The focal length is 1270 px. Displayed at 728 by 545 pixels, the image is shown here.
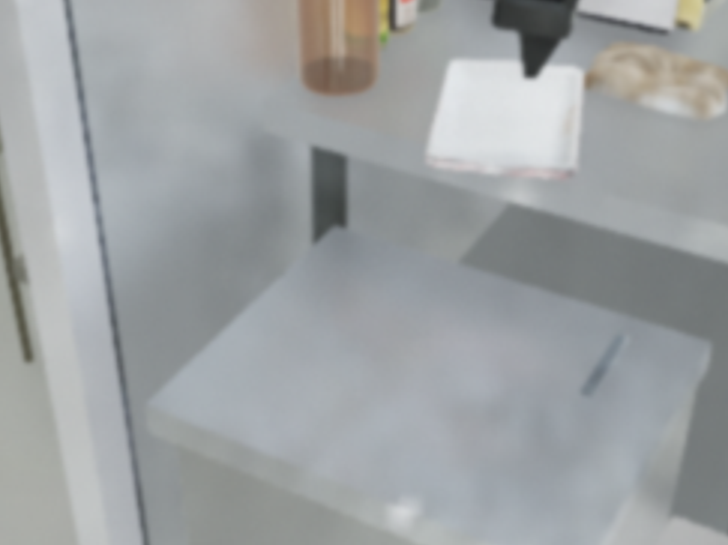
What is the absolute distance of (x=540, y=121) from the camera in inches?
48.16

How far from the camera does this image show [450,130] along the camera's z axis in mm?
1204

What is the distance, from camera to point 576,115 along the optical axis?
3.974 feet

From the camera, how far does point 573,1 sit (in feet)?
3.317

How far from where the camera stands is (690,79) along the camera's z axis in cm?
126.8

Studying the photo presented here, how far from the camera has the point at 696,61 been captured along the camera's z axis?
1301 millimetres

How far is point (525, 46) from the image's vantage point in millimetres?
1082

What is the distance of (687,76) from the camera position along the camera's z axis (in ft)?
4.172

